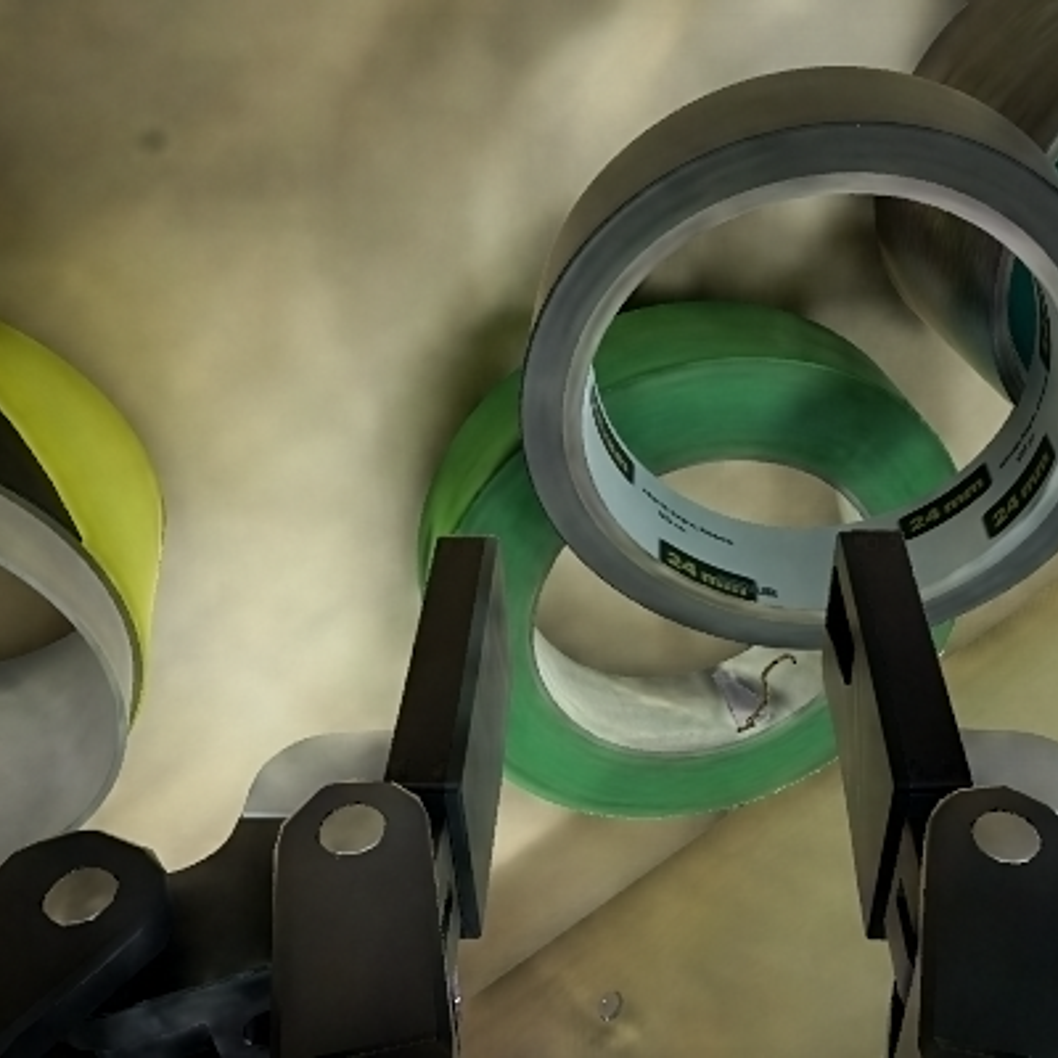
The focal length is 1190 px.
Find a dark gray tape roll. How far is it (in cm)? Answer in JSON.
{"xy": [757, 601], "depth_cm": 20.6}
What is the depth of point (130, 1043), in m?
0.088
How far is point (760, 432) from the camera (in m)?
0.223
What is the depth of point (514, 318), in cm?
22.7
